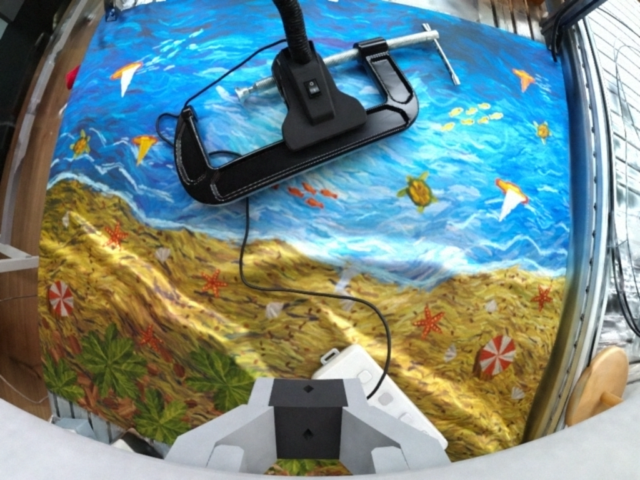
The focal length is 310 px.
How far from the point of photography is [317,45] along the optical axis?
0.361 metres

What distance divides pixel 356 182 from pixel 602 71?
1.546 ft

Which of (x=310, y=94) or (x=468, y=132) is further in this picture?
(x=468, y=132)

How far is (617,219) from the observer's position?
308mm

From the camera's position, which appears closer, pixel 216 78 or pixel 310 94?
pixel 310 94

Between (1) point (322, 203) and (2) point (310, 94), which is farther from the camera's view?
(1) point (322, 203)

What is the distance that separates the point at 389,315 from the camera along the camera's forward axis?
362mm

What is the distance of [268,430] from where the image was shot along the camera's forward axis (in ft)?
0.207

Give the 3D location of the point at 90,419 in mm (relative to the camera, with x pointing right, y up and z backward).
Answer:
(-381, -298, -361)

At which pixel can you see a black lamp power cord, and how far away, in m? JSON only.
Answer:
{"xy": [277, 289], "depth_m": 0.345}

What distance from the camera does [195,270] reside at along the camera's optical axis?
35.6 centimetres

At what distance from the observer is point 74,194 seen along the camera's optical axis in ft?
1.145

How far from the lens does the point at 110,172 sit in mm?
351

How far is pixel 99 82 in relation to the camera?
0.349 metres

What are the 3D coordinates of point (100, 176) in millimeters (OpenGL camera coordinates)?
(-303, 87, -351)

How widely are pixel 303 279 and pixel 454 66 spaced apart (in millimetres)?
359

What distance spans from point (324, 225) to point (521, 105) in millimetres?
351

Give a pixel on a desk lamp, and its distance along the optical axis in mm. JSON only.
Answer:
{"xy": [317, 108], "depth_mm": 306}

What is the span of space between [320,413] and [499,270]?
38.6 cm
